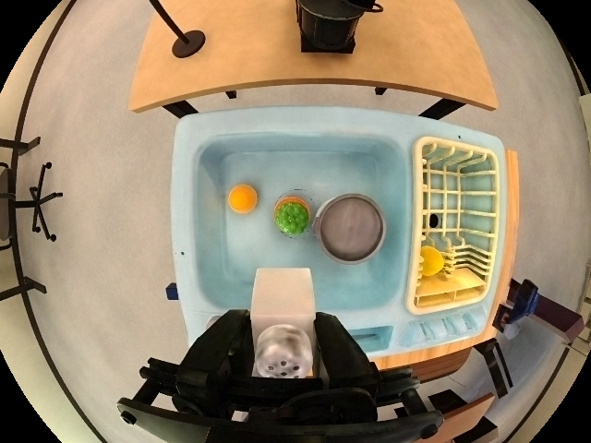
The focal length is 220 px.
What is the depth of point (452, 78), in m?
0.302
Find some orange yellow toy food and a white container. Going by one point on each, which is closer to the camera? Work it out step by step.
Orange yellow toy food: at (238, 199), depth ~ 21.2 cm
White container: at (293, 297), depth ~ 10.5 cm
Depths: 10.5 < 21.2
Closer to the camera: white container
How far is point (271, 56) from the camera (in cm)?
30.5
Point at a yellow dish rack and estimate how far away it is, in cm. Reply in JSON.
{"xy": [434, 297], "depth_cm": 21.3}
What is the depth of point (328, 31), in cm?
23.0
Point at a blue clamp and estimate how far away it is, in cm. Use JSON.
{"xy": [524, 292], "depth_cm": 23.4}
